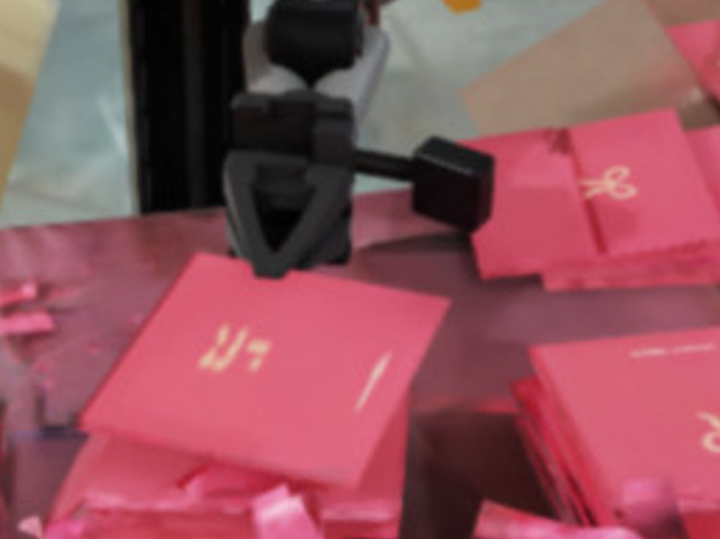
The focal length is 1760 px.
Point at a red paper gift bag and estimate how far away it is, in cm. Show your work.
Pixel: (182, 372)
Edges: (134, 336), (401, 394)
Span in pixels = sqrt((401 - 134)^2 + (394 - 336)^2) = 273 px
Physical span ≈ 13.7 cm
Distance from the camera = focal length * physical span / span in pixels = 1760 * 13.7 / 273 = 88.3 cm
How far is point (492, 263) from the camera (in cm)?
103.3
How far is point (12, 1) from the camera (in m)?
1.626
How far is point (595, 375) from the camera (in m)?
0.884
